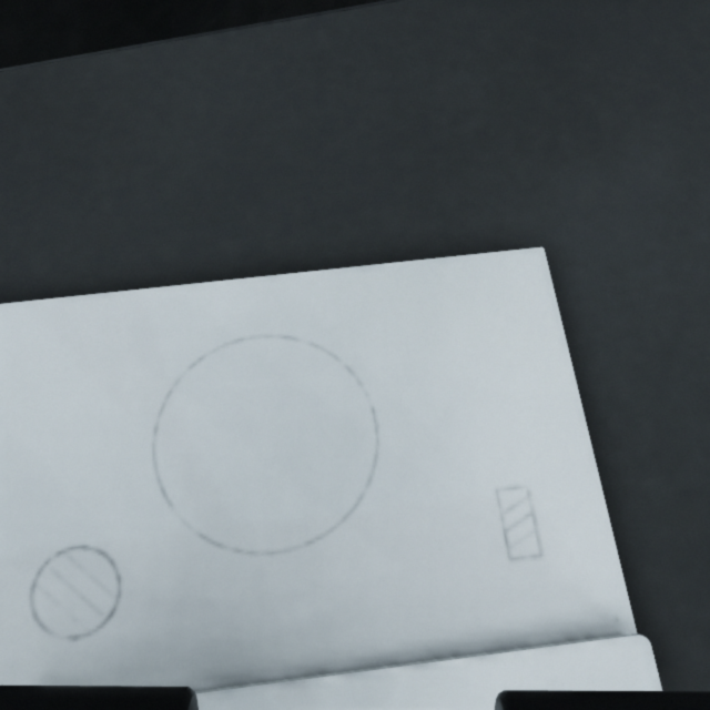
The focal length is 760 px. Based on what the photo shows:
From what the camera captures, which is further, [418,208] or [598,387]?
[418,208]

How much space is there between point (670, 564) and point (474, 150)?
141 mm

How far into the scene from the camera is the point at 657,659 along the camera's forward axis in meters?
0.20

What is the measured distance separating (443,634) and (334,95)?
0.18 m

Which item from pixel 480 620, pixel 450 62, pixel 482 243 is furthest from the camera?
pixel 450 62

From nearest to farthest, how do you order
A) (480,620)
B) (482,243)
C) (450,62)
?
(480,620) → (482,243) → (450,62)

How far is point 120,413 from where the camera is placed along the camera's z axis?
212mm

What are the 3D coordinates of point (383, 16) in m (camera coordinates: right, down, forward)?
(0.010, -0.122, 0.273)

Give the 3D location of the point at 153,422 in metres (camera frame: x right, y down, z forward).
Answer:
(-0.056, 0.019, 0.211)

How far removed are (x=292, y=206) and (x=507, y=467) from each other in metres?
0.11

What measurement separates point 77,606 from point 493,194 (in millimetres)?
172

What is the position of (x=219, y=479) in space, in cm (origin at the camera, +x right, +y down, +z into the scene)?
(-3.7, 3.4, 20.5)

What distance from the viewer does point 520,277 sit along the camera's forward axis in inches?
8.99

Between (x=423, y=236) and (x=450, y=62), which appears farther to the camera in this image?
(x=450, y=62)

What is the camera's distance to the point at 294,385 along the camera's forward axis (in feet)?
0.71

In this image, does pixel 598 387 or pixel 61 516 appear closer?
pixel 61 516

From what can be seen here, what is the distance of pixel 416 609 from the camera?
0.635 feet

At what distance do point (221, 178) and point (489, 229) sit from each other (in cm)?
8.8

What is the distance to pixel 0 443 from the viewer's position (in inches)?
8.20

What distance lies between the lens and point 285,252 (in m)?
0.24

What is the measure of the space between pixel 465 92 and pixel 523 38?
0.03 metres

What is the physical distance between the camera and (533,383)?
21.6 centimetres

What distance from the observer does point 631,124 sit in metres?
0.26
